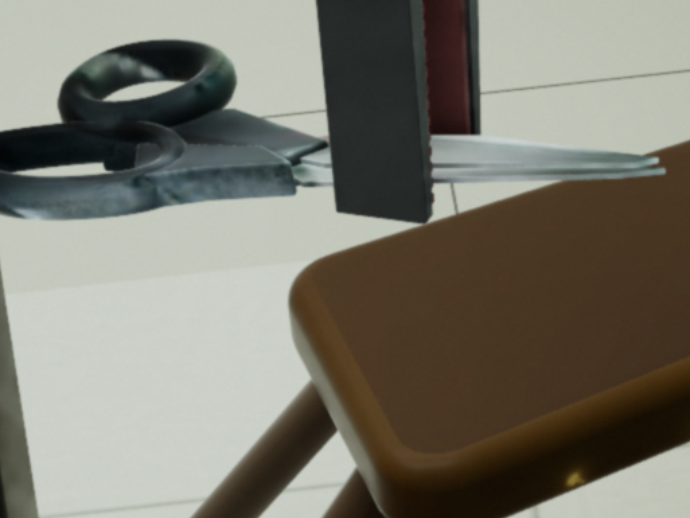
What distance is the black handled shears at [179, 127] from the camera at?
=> 1.02 m, roughly.
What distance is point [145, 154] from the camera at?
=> 1.00 m, roughly.
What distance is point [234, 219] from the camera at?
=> 2.73 m, roughly.
